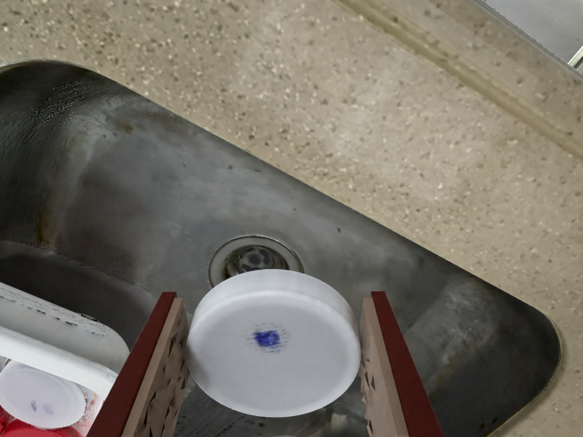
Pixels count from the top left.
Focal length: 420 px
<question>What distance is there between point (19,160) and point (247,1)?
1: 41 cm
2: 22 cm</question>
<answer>2</answer>
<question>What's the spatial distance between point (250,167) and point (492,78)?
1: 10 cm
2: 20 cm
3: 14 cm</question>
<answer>2</answer>
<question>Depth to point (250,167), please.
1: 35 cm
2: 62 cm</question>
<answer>1</answer>
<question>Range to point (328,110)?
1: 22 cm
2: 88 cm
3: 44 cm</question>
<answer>1</answer>
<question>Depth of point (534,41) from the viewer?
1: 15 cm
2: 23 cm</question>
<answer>2</answer>
